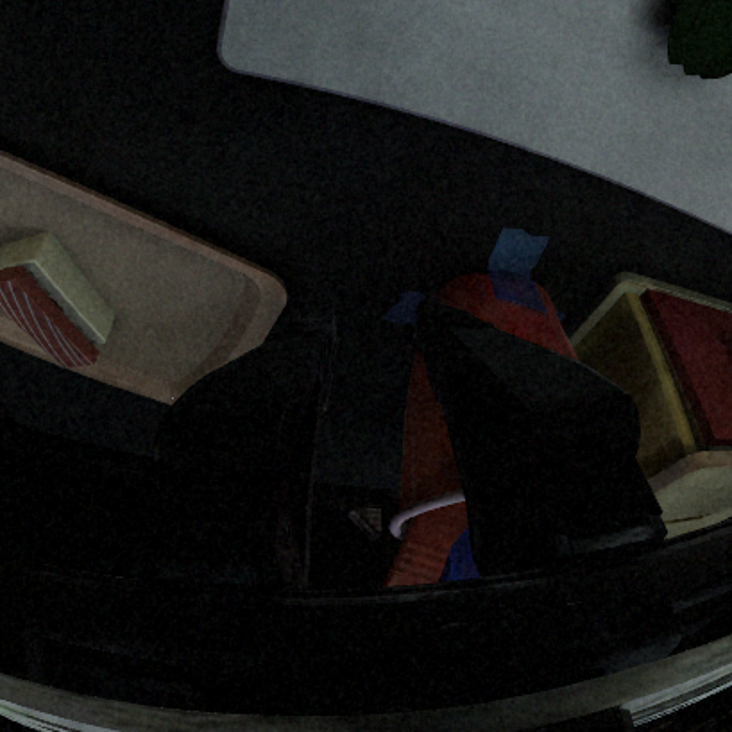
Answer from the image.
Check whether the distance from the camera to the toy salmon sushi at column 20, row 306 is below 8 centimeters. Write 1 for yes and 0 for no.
0
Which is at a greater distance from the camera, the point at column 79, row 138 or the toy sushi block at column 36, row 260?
toy sushi block at column 36, row 260
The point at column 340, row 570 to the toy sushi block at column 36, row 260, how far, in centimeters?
37.2
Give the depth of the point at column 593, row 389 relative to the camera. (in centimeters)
7.9
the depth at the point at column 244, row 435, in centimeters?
7.3
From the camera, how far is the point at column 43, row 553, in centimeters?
36.1
